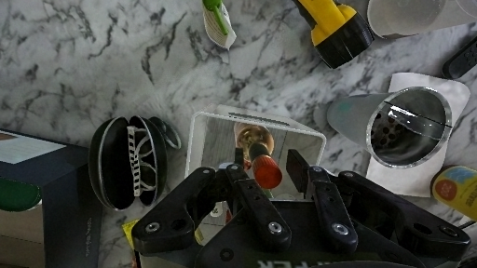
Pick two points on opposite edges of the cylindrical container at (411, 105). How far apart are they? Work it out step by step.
Actual size: about 9.2 cm
Edge pixels: (386, 93), (397, 169)
Size in the image = sqrt((397 - 386)^2 + (169 - 93)^2) = 77 px
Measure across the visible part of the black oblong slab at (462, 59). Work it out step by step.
Actual size: about 3.7 cm
Edge pixels: (456, 52), (470, 68)
Size in the image = sqrt((470 - 456)^2 + (68 - 52)^2) = 21 px
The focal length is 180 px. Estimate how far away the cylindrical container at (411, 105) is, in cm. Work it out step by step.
Distance = focal length * actual size / size in the image = 180 * 9.2 / 77 = 21.5 cm
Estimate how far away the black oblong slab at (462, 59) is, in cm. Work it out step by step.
Distance = focal length * actual size / size in the image = 180 * 3.7 / 21 = 31.7 cm
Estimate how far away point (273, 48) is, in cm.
29.4
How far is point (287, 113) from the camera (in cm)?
32.3
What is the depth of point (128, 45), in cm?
28.5
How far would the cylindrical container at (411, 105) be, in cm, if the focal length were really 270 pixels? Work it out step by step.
Distance = focal length * actual size / size in the image = 270 * 9.2 / 77 = 32.3 cm
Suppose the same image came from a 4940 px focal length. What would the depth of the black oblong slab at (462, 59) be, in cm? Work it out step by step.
Distance = focal length * actual size / size in the image = 4940 * 3.7 / 21 = 870.4 cm
